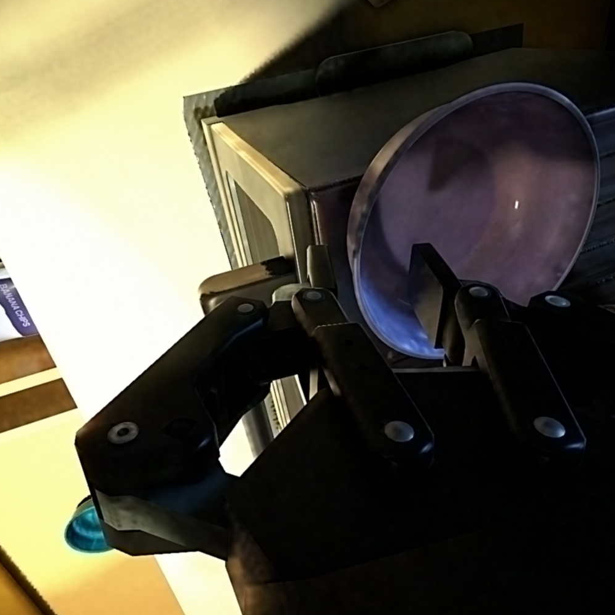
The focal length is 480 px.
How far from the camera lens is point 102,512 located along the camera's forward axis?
8.5 cm

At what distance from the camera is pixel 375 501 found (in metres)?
0.073

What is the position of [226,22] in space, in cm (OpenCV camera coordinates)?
(-6.5, -23.1, 38.5)

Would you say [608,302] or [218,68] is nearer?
[608,302]

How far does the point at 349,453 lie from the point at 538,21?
554mm

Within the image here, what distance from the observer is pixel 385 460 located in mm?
73

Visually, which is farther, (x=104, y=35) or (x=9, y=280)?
(x=9, y=280)

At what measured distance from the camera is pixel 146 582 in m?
0.979

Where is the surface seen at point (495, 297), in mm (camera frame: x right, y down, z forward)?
(50, -3, 127)

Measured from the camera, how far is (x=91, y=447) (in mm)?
80

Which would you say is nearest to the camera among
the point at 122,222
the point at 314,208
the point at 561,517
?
the point at 561,517

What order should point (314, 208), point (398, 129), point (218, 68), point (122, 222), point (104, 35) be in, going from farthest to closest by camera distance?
point (122, 222) > point (218, 68) > point (104, 35) > point (398, 129) > point (314, 208)

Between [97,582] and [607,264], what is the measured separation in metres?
1.033

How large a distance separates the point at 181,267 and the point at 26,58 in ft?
0.673

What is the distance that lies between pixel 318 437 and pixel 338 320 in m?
0.036

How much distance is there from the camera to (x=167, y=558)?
25.91 inches

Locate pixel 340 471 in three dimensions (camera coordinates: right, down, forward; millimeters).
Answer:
(5, 27, 78)

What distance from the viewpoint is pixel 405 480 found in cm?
7.4

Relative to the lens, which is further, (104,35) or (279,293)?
(104,35)

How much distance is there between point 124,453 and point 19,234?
39.9cm

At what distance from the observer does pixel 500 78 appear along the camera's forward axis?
34.5cm

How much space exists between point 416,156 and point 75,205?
319 millimetres

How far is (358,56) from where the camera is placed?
0.425 metres
